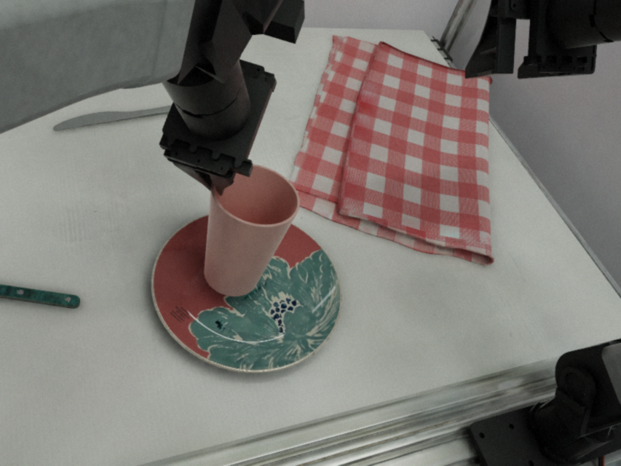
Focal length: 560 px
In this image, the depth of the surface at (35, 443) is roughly 0.50 m.
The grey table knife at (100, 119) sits 0.77 m from the camera.
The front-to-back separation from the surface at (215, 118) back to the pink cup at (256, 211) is 0.19 m.
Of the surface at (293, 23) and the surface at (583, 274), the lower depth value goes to the surface at (293, 23).
